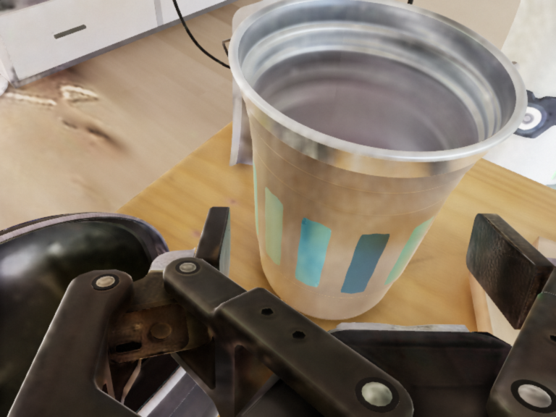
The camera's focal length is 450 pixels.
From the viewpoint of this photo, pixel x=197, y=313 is 10.0 cm away.
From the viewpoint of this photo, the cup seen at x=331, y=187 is 14.1 cm away.
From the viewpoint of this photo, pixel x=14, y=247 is 17.5 cm away.
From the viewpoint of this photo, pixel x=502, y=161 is 58.1 cm away.
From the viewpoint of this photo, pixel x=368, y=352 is 9.0 cm away.
